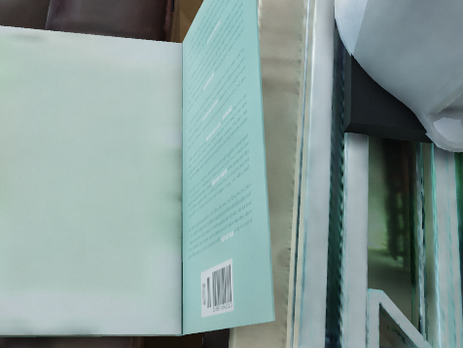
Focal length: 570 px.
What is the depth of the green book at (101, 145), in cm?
44.5
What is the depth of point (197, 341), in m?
1.051
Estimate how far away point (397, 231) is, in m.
0.369
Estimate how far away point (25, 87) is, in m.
0.440
